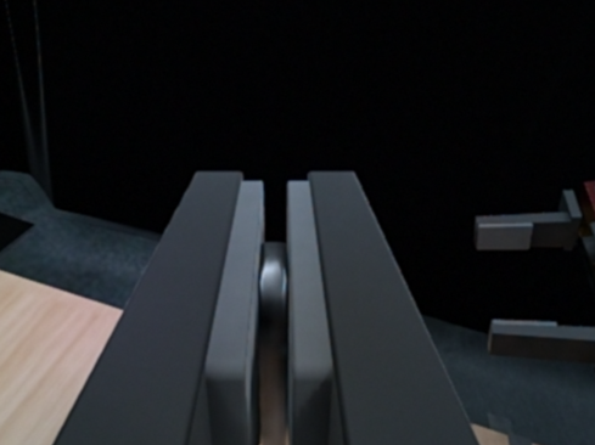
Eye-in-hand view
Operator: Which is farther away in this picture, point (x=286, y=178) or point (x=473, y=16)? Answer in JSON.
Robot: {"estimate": "point (x=286, y=178)"}
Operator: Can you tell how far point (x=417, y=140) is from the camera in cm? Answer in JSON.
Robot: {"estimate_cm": 101.1}
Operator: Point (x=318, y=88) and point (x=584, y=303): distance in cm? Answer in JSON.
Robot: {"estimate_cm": 82.9}
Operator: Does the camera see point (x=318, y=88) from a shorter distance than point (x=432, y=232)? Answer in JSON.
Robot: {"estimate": true}
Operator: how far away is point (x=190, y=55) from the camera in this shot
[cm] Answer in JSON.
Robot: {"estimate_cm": 102.5}
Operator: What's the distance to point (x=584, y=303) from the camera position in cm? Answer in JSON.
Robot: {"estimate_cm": 117.5}
